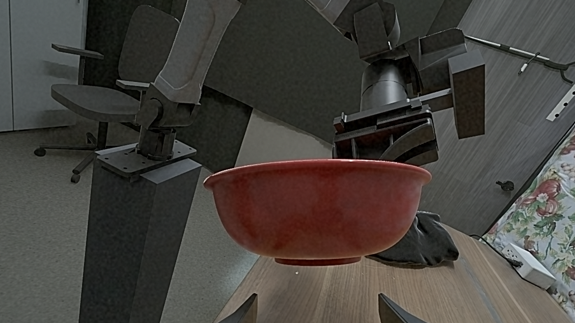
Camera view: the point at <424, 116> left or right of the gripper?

right

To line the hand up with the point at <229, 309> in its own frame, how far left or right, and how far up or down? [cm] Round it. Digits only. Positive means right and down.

(-10, 7)

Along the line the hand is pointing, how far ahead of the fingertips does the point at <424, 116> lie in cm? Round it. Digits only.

7

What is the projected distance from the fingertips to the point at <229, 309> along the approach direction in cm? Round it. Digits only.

16

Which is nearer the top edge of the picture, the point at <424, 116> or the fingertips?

the point at <424, 116>

